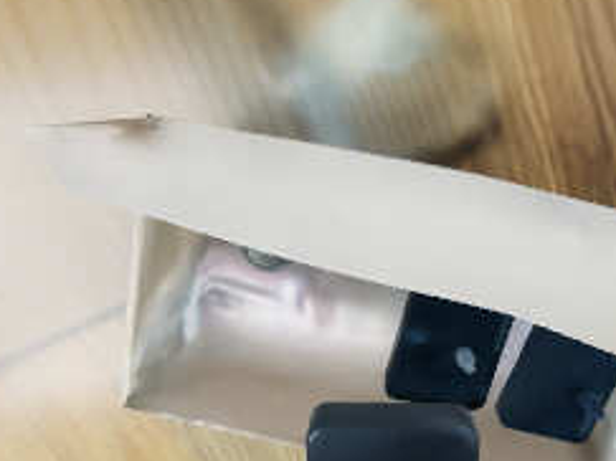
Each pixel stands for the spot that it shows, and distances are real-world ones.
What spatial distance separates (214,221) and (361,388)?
12.1cm

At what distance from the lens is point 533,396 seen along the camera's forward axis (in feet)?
0.647

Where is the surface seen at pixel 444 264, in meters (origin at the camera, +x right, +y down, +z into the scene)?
(0.041, 0.011, 0.137)

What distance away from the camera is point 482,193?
5.26 inches

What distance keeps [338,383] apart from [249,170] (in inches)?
4.84

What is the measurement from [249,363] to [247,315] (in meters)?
0.024

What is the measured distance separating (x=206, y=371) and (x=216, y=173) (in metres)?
0.116

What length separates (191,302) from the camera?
20.0 centimetres

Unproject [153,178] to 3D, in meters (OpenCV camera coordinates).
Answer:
(-0.042, -0.012, 0.143)

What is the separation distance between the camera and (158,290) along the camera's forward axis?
17.8 centimetres

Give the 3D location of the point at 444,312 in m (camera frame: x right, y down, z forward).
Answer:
(0.058, 0.037, 0.194)

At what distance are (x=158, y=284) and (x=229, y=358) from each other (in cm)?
6.3

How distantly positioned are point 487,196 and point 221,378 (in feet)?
0.479

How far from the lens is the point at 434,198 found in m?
0.135

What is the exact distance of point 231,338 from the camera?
220mm

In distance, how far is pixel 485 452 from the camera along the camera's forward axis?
0.191 m

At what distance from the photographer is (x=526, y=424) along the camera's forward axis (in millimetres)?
200

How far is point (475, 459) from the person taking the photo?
11.2 cm
